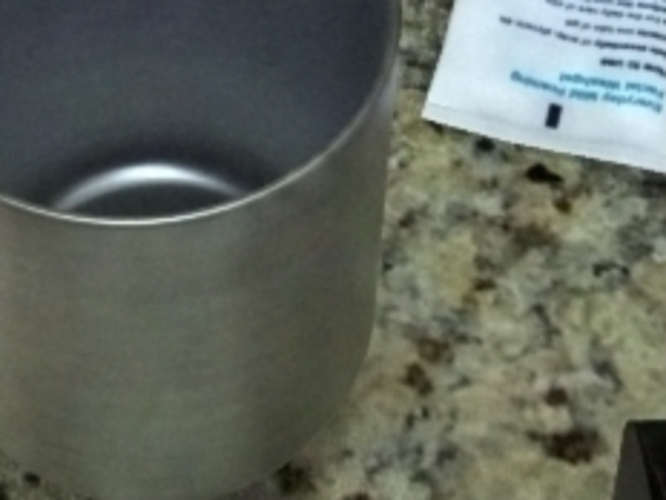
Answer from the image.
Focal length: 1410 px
camera to the metal cup at x=205, y=99 distance pls
Answer in a sentence.
Its depth is about 0.291 m.
camera to pixel x=632, y=260 distance pls
Answer in a sentence.
Its depth is about 0.319 m.
camera to pixel x=30, y=285 distance pls
Answer in a sentence.
Its depth is about 0.201 m.
camera to pixel x=90, y=395 distance pls
Answer in a sentence.
Its depth is about 0.225 m.
camera to pixel x=472, y=484 distance pls
Answer in a sentence.
Its depth is about 0.289 m.
camera to pixel x=498, y=251 distance pls
Answer in a sentence.
Its depth is about 0.318 m.
How far into the scene is pixel x=93, y=196, counting from the camera? Tell me briefly.
0.304 m or so.
I'd like the distance from the camera to pixel x=18, y=337. Tell me briefly.
0.216 m, roughly.
